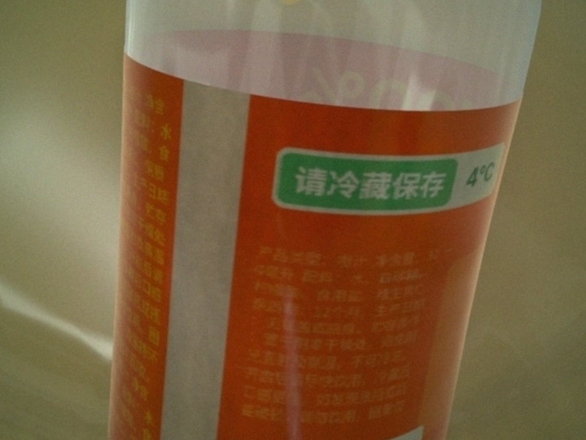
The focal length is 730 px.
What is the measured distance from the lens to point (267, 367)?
9.4 centimetres

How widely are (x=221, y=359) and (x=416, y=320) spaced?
26mm

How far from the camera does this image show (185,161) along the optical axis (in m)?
0.089

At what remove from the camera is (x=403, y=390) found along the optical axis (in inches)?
3.97

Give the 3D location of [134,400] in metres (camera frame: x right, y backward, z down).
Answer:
(-0.024, -0.109, 0.027)

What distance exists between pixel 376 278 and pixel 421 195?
0.012m

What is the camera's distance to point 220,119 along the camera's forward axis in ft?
0.278

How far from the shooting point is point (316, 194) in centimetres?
8.5

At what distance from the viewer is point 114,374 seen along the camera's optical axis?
116mm

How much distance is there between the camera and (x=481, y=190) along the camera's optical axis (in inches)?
3.76

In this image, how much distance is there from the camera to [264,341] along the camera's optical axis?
0.305ft

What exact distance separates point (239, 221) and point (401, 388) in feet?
0.111

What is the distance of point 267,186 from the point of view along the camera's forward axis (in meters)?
0.085

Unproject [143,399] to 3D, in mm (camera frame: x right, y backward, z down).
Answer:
(-22, -106, 26)

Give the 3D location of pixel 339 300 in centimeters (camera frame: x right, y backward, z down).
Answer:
(0.6, -9.1, 1.0)

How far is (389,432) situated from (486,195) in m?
0.036

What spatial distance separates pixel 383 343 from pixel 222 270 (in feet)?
0.076
